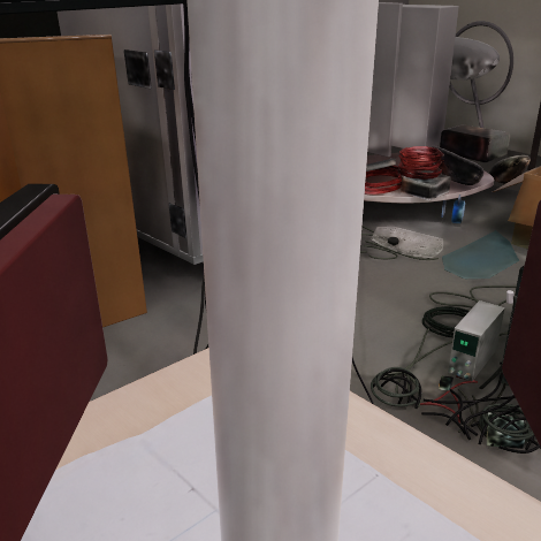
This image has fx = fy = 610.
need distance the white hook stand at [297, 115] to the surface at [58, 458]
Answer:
Approx. 4.2 cm
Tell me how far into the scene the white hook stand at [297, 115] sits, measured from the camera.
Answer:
Approx. 5.8 cm
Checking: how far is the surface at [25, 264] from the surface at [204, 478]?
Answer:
Approx. 49.2 cm
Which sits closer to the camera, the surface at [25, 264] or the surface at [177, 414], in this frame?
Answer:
The surface at [25, 264]
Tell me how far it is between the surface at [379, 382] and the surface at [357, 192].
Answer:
Approx. 170.7 cm
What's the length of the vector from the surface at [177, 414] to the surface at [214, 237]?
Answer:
Approx. 55.3 cm
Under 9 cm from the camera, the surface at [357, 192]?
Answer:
Yes
